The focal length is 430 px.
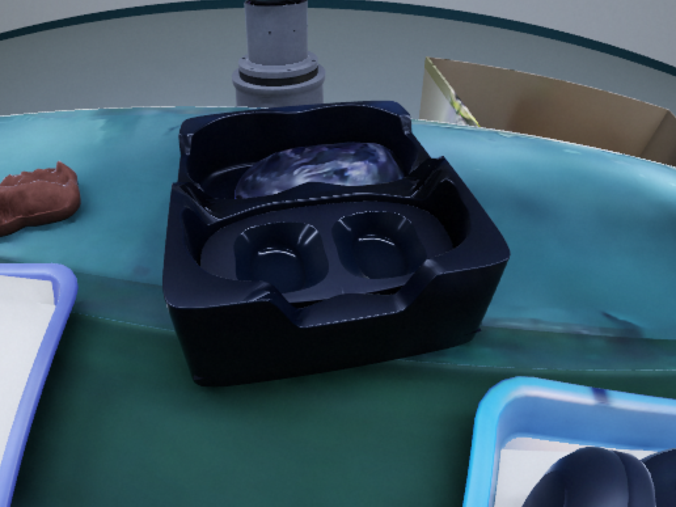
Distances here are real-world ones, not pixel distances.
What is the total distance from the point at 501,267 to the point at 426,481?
12.8cm

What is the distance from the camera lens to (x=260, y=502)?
0.666 ft

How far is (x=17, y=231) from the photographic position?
34.6cm

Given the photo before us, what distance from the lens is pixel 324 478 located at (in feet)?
0.707

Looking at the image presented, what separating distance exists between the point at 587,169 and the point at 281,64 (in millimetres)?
472

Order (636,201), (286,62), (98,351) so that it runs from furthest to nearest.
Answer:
(286,62), (636,201), (98,351)

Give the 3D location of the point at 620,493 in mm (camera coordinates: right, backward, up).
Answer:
(119, -132, -99)

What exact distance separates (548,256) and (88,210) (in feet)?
1.437

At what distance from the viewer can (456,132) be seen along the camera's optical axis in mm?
505

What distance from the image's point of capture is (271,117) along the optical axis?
0.345 metres

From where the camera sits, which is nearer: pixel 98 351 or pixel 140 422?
pixel 140 422

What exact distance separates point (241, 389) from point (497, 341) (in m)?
0.179

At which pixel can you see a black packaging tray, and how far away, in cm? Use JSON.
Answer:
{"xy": [256, 334], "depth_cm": 21.9}

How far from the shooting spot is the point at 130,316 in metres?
0.288

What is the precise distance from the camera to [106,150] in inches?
17.90

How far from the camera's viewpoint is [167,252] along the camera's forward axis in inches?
8.65

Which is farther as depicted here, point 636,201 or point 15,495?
point 636,201

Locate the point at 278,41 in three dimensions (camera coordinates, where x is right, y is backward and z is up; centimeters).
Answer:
(-8.7, -59.6, 32.5)
